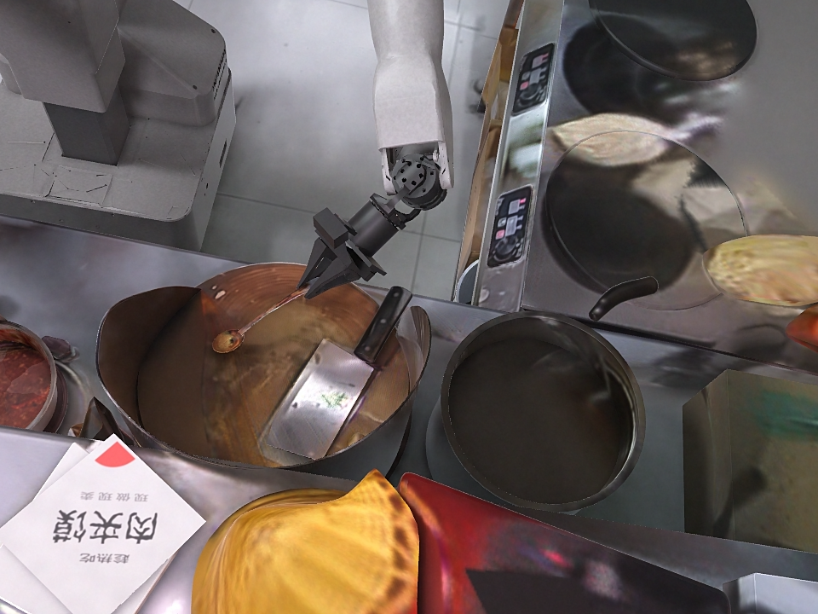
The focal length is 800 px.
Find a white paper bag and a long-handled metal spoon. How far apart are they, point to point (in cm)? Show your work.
White paper bag: pixel (114, 518), depth ~ 70.7 cm
Long-handled metal spoon: pixel (226, 341), depth ~ 105.4 cm
Gap across the image ~ 14.2 cm
Depth gap = 105.4 - 70.7 = 34.7 cm
Total distance = sqrt(gap across the image**2 + depth gap**2) = sqrt(14.2**2 + 34.7**2) = 37.5 cm
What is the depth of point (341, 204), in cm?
222.4
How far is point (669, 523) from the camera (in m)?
1.17
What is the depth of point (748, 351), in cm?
132.4
